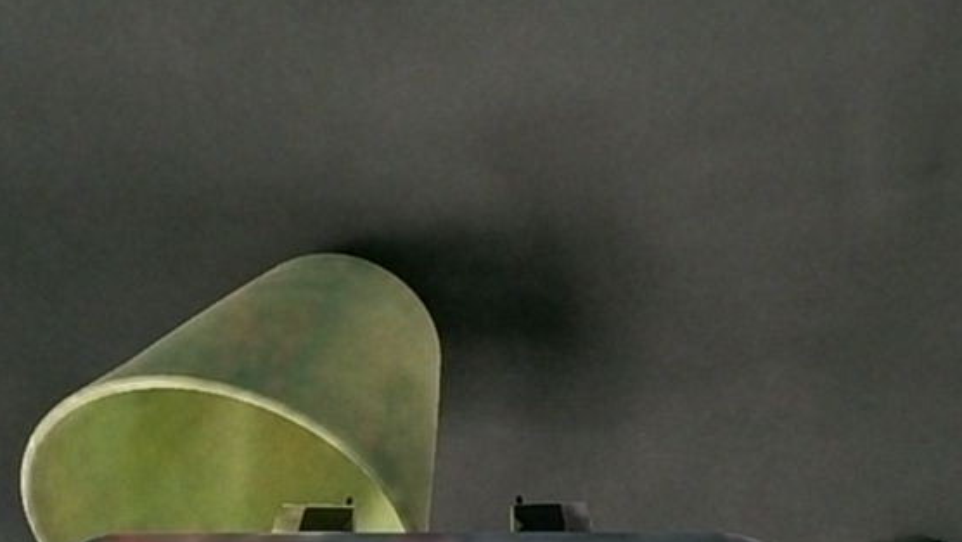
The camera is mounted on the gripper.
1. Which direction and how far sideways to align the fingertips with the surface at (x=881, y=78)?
right by 0.097 m
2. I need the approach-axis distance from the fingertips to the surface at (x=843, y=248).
0.054 m
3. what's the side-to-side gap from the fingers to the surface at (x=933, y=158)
right by 0.113 m
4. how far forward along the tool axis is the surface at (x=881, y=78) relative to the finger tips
0.055 m
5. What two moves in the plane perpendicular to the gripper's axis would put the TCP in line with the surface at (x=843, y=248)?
right by 0.100 m; up by 0.039 m
